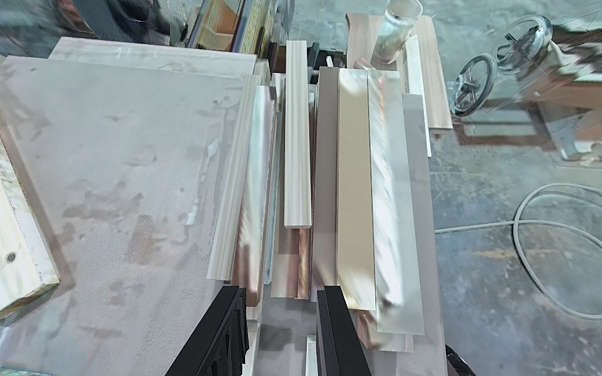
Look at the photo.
How far to go forward till I'm level with the pale slat @ x=298, y=165? Roughly is fine. Use a full sentence. -> The approach depth from the fingertips to the pale slat @ x=298, y=165 is about 4 inches.
Would the slat @ x=258, y=204 remain out ahead of the end effector after it moves 1.9 inches forward? -> Yes.
Which gripper-frame move puts the fingers right at pixel x=300, y=175? Roughly is fine. Use a full sentence. -> Relative to the gripper's fingertips, pixel x=300, y=175 is positioned 0 inches right, 2 inches up and 4 inches forward.
